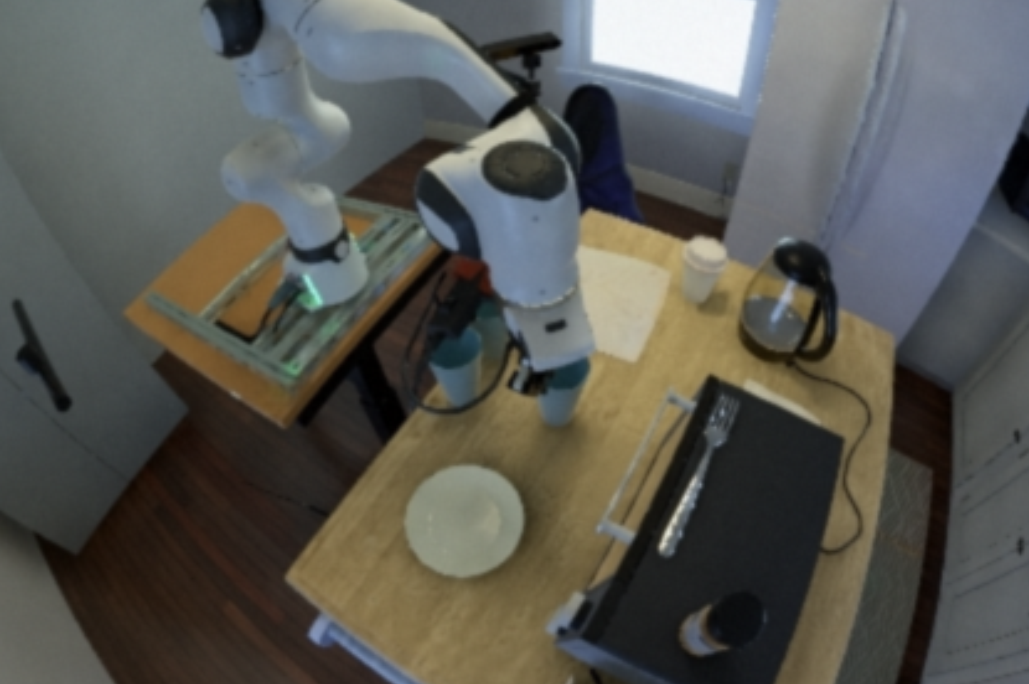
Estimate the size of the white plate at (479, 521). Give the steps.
True size ≈ 17.2 cm
Edge pixels: (404, 521), (523, 521)
Size in pixels = 523 - 404 = 119 px
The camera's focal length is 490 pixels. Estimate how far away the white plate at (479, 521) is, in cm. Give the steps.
Depth = focal length * true size / size in pixels = 490 * 17.2 / 119 = 70.8 cm
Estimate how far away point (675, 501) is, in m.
0.489
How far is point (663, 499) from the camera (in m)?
0.493
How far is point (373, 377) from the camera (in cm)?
117.7
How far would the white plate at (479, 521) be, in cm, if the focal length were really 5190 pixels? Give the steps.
Depth = focal length * true size / size in pixels = 5190 * 17.2 / 119 = 750.2 cm
